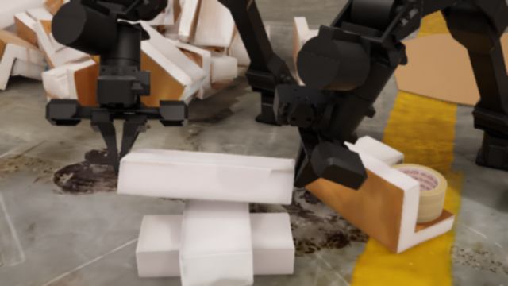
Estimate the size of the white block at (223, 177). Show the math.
Real size ≈ 22.7 cm
Edge pixels: (119, 171), (293, 182)
Size in pixels = √((293 − 119)² + (182 − 171)²) = 174 px
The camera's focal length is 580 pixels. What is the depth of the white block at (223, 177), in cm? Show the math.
Depth = focal length × real size ÷ size in pixels = 580 × 22.7 ÷ 174 = 75.7 cm
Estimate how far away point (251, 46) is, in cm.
113.4
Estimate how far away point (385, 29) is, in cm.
65.7
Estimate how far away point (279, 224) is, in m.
0.853
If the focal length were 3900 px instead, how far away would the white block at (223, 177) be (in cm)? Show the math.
Depth = focal length × real size ÷ size in pixels = 3900 × 22.7 ÷ 174 = 508.8 cm
